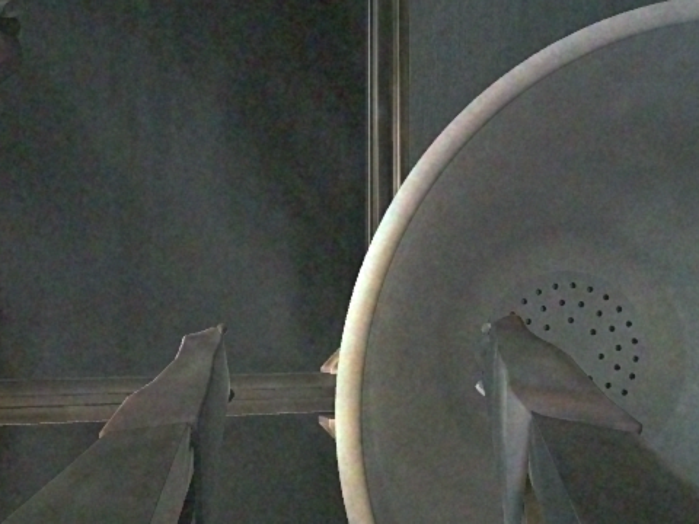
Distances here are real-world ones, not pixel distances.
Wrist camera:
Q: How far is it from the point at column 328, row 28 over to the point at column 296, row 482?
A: 0.26 metres
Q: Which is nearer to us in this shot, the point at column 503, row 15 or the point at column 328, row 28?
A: The point at column 503, row 15
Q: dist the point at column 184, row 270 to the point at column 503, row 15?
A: 0.21 metres
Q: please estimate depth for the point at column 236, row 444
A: 0.43 metres
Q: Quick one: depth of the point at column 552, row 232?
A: 0.22 metres
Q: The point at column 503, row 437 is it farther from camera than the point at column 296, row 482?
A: No
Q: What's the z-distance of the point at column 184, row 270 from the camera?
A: 0.43 metres
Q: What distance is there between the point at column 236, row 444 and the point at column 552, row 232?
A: 0.27 metres
